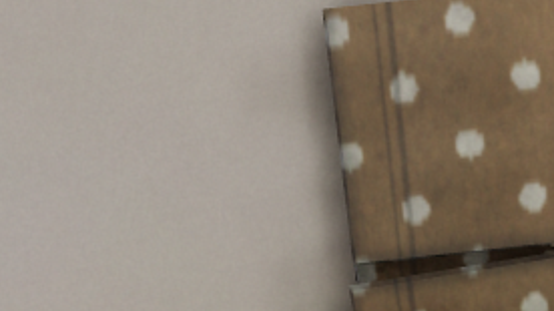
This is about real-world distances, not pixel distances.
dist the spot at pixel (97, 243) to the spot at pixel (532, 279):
14 centimetres
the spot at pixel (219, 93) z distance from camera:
17 centimetres
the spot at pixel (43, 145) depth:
18 centimetres
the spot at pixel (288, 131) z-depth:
17 centimetres
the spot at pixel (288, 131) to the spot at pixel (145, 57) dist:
5 centimetres
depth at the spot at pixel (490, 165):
15 centimetres
